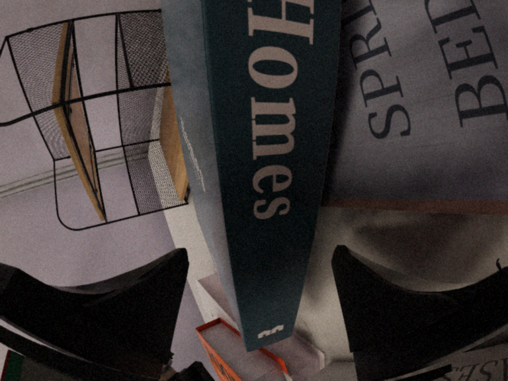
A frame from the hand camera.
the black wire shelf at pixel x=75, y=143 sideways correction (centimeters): left: 18.4
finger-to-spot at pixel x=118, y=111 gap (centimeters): 38.8
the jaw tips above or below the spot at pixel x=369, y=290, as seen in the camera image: above
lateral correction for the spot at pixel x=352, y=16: right
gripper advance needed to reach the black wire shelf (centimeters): 10.2
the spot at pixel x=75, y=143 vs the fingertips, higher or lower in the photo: higher
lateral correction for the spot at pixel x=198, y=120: left
